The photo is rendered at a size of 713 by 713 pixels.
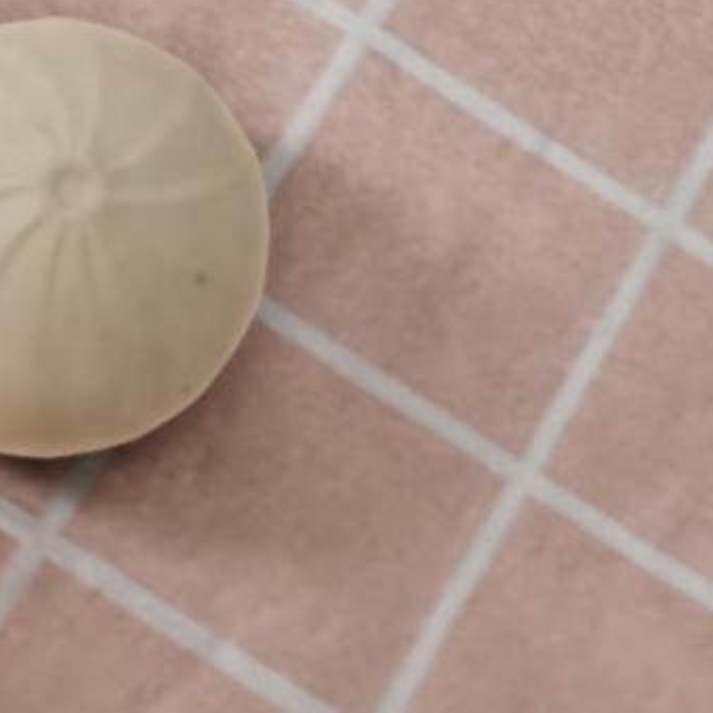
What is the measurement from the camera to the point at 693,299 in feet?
0.915

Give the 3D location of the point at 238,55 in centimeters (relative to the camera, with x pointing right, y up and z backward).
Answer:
(-1.5, 3.9, -27.1)

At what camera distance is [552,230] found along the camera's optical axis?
0.276 metres

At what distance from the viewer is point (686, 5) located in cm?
28.6

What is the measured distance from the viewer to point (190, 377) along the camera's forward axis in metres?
0.238

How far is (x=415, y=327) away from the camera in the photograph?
270 millimetres

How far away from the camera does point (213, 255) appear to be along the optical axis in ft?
0.767

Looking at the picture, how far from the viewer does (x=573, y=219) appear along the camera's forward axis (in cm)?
27.7

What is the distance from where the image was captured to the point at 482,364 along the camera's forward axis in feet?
0.889

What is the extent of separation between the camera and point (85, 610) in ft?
0.830
